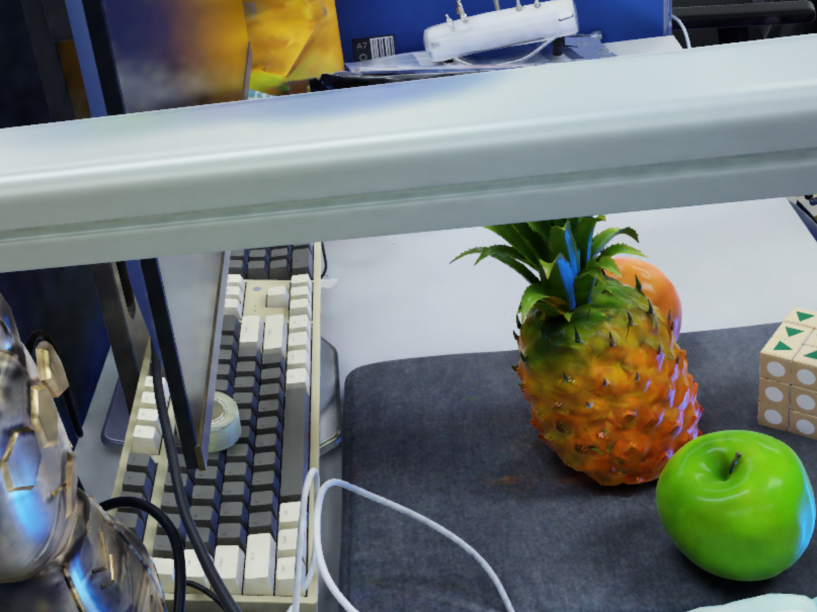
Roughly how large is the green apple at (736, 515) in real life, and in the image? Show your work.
Actual span ≈ 8.0 cm
Edge pixels: (736, 429), (736, 580)
Apparent span = 580 − 429 = 151 px
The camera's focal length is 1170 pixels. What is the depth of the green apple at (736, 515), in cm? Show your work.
Depth = focal length × actual span / apparent span = 1170 × 8.0 / 151 = 62.0 cm
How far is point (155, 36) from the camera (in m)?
0.584
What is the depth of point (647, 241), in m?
1.023
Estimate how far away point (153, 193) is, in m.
0.217
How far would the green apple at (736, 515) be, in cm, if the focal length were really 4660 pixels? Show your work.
Depth = focal length × actual span / apparent span = 4660 × 8.0 / 151 = 246.9 cm
